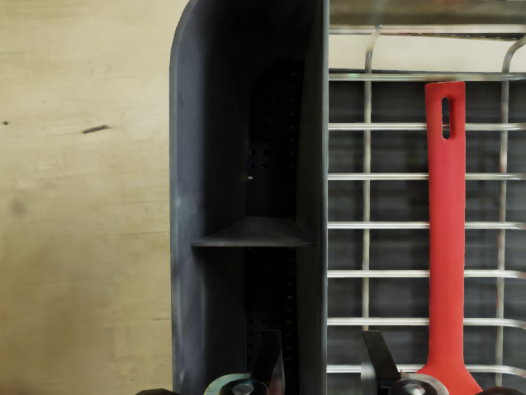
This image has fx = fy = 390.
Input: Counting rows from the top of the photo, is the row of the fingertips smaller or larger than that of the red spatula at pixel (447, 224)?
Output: Larger.
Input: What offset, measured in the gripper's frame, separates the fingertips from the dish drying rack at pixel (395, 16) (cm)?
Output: 4.1 centimetres right, 14.8 centimetres up, 7.6 centimetres forward.
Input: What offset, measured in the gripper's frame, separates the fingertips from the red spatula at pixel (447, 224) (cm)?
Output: 7.7 centimetres right, 3.5 centimetres up, 9.6 centimetres forward.
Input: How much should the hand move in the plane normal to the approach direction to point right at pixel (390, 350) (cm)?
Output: 5.0 centimetres right, 5.4 centimetres down.
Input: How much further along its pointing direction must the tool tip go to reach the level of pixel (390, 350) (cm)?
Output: 12.2 centimetres.
